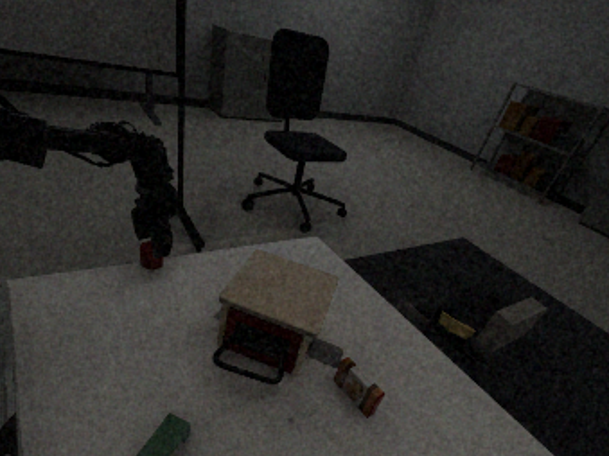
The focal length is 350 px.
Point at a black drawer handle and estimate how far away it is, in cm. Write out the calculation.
Position in the image: (266, 342)
Endpoints: (224, 337), (294, 362)
Apparent size = sqrt((294 - 224)^2 + (362 - 337)^2) = 74 px
Actual size ≈ 11.4 cm
Distance from the camera = focal length * actual size / apparent size = 350 * 11.4 / 74 = 53.9 cm
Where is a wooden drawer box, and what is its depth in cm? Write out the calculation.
Position in the image: (268, 286)
Endpoints: (221, 290), (321, 327)
Apparent size = sqrt((321 - 221)^2 + (327 - 290)^2) = 107 px
Actual size ≈ 15.2 cm
Distance from the camera = focal length * actual size / apparent size = 350 * 15.2 / 107 = 49.7 cm
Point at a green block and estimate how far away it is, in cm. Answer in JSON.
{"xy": [153, 449], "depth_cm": 38.0}
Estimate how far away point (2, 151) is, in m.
0.229
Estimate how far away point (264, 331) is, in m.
0.501
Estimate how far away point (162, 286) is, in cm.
63.0
